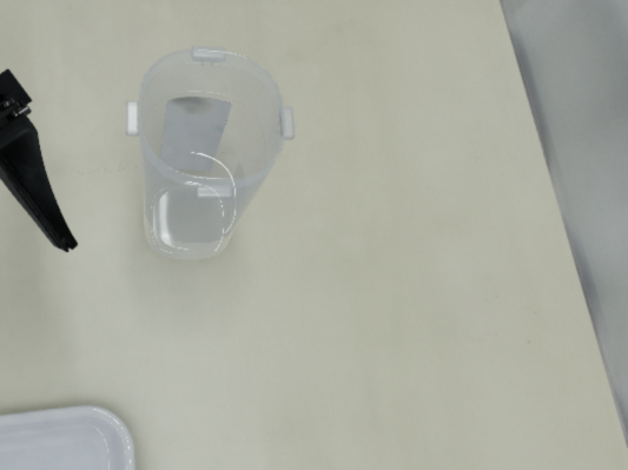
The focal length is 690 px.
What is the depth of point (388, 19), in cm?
60.7
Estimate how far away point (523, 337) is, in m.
0.533
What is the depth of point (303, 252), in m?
0.524
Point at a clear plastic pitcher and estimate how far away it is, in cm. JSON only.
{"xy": [199, 99], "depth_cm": 41.8}
